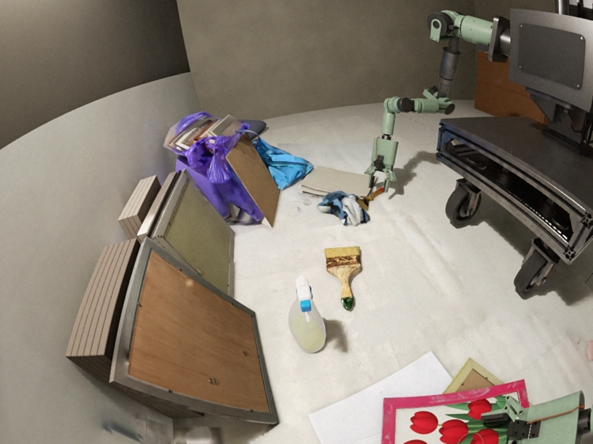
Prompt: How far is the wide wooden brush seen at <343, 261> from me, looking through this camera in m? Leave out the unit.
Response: 0.747

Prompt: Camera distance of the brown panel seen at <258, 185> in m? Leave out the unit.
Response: 0.949

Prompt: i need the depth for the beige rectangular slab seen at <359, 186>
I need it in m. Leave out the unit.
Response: 1.090

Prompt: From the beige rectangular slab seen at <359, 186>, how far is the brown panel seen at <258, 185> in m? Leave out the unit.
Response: 0.438

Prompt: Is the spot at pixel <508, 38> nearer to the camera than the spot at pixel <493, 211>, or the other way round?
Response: spot at pixel <508, 38>

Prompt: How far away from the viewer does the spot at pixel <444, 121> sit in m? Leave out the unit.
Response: 0.645

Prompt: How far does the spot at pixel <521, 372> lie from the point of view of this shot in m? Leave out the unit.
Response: 0.379

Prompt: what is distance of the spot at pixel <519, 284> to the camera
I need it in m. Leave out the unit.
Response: 0.499

